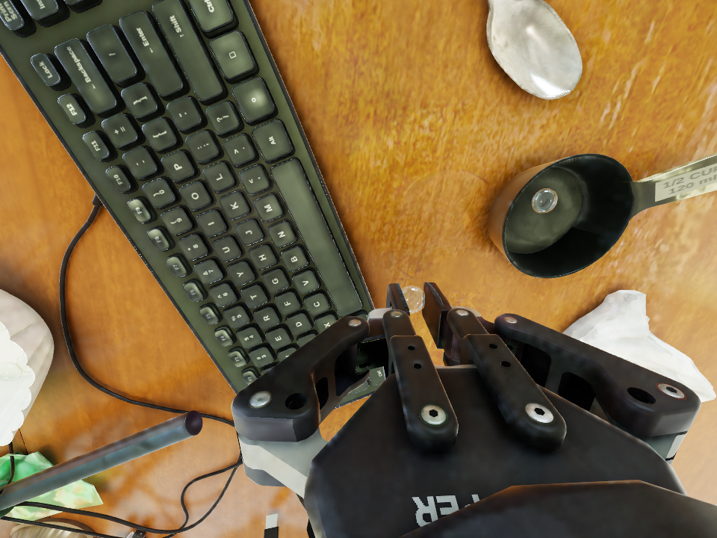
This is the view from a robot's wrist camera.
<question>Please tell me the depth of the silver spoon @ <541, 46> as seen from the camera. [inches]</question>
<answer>6.8 inches</answer>
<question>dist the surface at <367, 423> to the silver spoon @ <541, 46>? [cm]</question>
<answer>23.1 centimeters</answer>
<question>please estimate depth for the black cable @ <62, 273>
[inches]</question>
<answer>8.8 inches</answer>
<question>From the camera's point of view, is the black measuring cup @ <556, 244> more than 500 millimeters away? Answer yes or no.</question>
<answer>no</answer>
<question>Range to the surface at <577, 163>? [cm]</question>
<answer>18.3 centimeters</answer>
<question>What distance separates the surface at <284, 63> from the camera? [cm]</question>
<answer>18.2 centimeters</answer>
